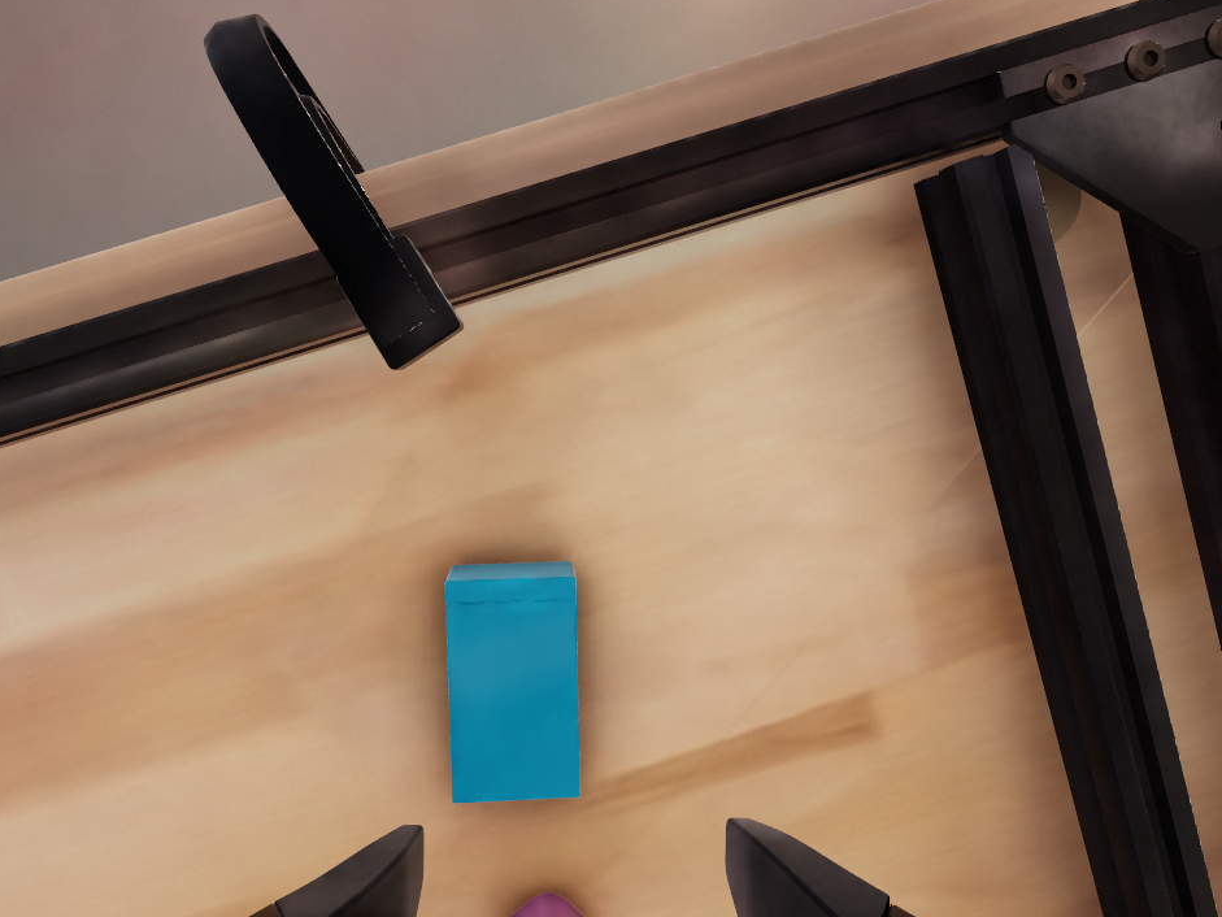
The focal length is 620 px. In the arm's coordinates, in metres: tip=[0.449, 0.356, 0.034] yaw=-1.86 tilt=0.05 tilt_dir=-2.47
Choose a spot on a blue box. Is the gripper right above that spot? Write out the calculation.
Blue box: at (531, 709)
Spot straight below the gripper: (564, 708)
Offset right in the picture ≈ -0.008 m
Offset up in the picture ≈ 0.000 m
Picture right, in the arm's axes = (cos(yaw), sin(yaw)) = (cos(-1.86), sin(-1.86)) = (-0.285, -0.958)
Picture up, in the arm's axes = (-sin(yaw), cos(yaw)) = (0.958, -0.285)
Move = offset right · picture right + offset up · picture up = -0.008 · (-0.285, -0.958) + 0.000 · (0.958, -0.285) = (0.002, 0.008) m
New position = tip + move = (0.449, 0.356) + (0.002, 0.008) = (0.451, 0.364) m
Distance to move = √(0.002² + 0.008²) = 0.008 m
Lined up (within 0.02 m)? 0.008 < 0.02, so yes
